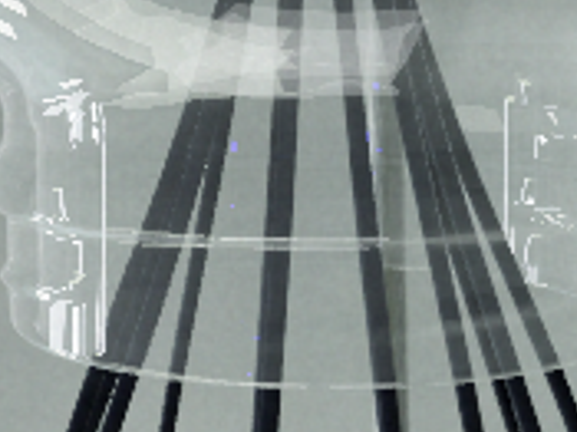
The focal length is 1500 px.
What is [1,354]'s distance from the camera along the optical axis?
93.5 cm

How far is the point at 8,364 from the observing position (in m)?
0.937

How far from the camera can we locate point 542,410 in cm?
102.8

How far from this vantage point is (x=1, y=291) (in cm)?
92.9
